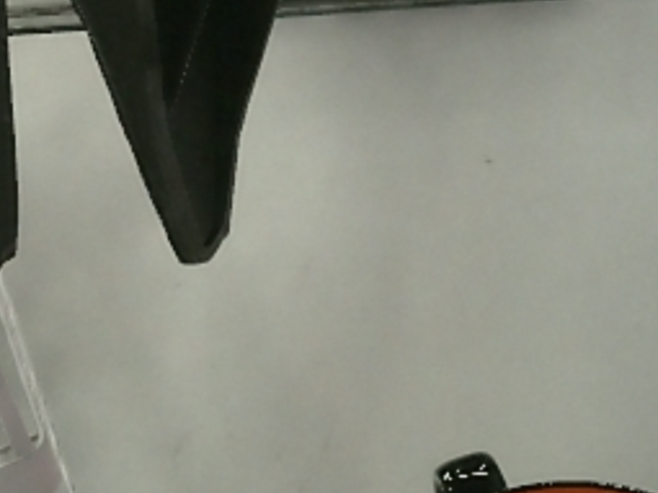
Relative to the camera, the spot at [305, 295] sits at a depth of 65.9 centimetres.
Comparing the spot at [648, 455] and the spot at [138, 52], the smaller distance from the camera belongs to the spot at [138, 52].
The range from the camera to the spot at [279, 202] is 70.6 centimetres.
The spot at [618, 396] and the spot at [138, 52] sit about 29.2 centimetres from each other.
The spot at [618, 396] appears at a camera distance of 59.2 centimetres.
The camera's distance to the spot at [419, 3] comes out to 80.0 centimetres.
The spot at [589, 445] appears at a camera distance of 57.8 centimetres.
